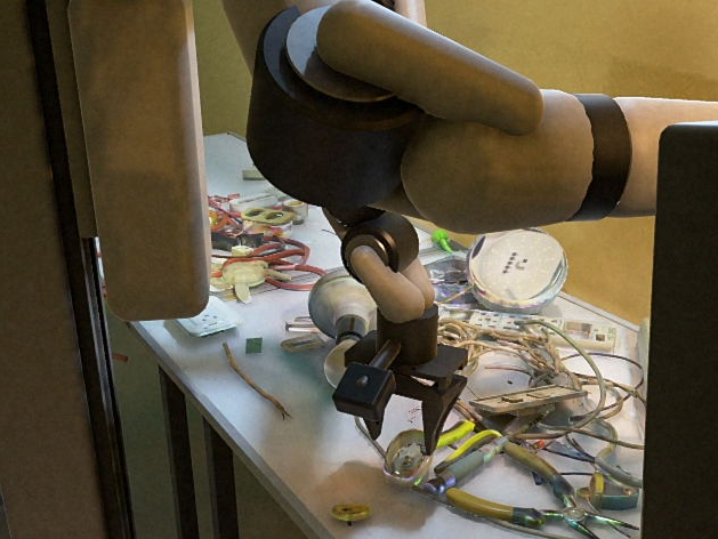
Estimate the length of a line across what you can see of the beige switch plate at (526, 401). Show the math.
Real span ≈ 11.5 cm
Edge pixels: (485, 409), (587, 391)
Apparent span = √((587 − 485)² + (409 − 391)²) = 104 px
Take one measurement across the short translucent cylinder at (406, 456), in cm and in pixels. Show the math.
Real span ≈ 4.5 cm
Edge pixels: (387, 447), (429, 468)
Apparent span = √((429 − 387)² + (468 − 447)²) = 47 px
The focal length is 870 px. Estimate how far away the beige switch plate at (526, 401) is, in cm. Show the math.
Depth = focal length × real span / apparent span = 870 × 11.5 / 104 = 96.2 cm
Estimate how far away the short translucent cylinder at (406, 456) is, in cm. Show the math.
Depth = focal length × real span / apparent span = 870 × 4.5 / 47 = 83.3 cm
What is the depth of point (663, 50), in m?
1.054
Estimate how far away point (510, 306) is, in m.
1.169
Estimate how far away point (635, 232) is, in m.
1.155
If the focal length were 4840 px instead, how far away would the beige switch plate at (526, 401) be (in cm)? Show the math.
Depth = focal length × real span / apparent span = 4840 × 11.5 / 104 = 535.2 cm
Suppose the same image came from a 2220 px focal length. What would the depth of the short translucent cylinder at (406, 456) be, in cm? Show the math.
Depth = focal length × real span / apparent span = 2220 × 4.5 / 47 = 212.6 cm
